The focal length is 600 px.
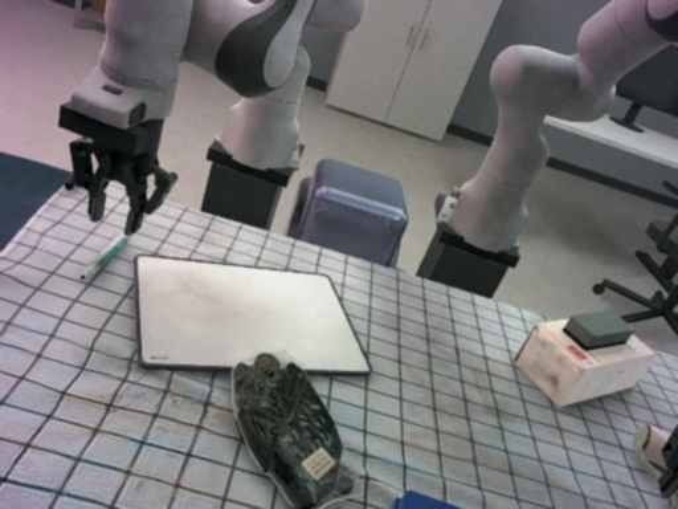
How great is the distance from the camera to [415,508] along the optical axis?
22.48 inches

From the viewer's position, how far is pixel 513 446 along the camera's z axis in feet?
2.555

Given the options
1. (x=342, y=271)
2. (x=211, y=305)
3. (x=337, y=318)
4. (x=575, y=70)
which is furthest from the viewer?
(x=575, y=70)

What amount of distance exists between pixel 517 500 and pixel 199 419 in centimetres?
37.6

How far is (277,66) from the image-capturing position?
69.1 centimetres

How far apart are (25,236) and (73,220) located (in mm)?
80

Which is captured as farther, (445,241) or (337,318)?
(445,241)

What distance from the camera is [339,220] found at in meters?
1.228

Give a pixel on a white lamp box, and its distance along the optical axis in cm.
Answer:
(566,358), 86.5 cm

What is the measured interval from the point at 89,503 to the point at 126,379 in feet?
0.509

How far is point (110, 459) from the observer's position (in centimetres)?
57.4

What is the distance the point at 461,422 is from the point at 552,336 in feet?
0.704

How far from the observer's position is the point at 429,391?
81.7 centimetres

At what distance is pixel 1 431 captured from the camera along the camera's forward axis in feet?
1.843

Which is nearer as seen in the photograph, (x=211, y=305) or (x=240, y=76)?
(x=240, y=76)

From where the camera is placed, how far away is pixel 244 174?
3.986ft

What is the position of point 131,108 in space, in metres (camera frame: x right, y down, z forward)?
(-0.221, -0.156, 0.645)

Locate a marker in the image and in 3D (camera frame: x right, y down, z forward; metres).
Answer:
[94,263], at (-0.320, 0.011, 0.791)

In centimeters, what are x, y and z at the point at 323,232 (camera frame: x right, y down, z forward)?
(-3.1, -4.5, 124.2)

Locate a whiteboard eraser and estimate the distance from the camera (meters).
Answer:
[609, 325], 0.916 meters
